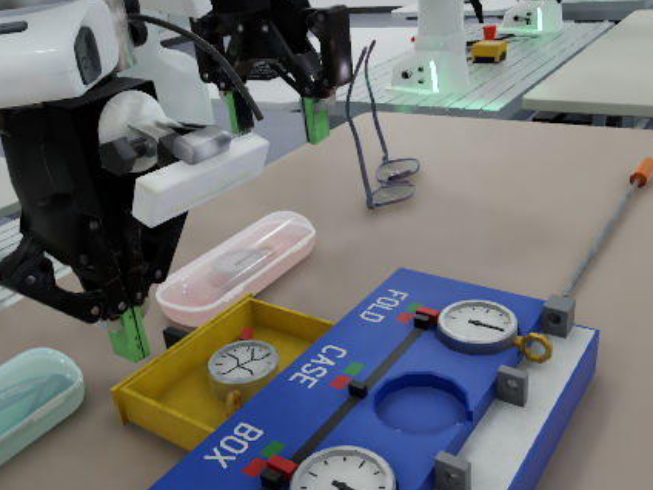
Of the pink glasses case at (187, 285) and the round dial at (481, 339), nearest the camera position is the round dial.
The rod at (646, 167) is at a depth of 26.2 inches.
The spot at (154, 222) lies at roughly 11.4 inches from the camera.
